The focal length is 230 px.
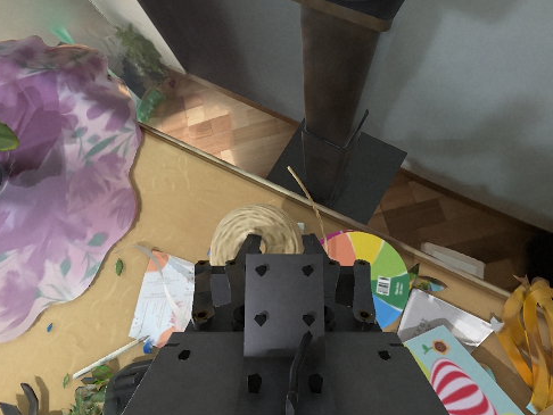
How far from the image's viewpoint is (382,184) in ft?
3.732

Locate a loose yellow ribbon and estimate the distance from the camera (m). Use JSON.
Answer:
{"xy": [552, 370], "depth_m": 0.288}

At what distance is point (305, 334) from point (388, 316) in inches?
9.54

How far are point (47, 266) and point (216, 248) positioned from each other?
1.448 feet

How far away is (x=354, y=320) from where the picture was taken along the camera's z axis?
0.335ft

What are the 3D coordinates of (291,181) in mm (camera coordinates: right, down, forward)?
(84, -138, 1212)

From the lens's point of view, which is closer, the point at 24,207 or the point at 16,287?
the point at 16,287

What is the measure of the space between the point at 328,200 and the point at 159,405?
3.703ft

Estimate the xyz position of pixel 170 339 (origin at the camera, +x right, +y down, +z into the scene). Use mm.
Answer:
(-40, 50, 87)

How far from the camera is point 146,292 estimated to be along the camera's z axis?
0.401 meters

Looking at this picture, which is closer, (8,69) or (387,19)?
(387,19)

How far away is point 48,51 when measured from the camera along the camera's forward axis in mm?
544

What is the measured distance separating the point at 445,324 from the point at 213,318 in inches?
14.36

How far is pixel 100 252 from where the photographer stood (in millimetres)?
423

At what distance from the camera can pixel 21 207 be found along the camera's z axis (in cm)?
46.9

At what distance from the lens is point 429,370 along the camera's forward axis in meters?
0.282

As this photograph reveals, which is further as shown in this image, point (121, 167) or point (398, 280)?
point (121, 167)

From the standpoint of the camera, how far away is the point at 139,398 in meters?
0.067
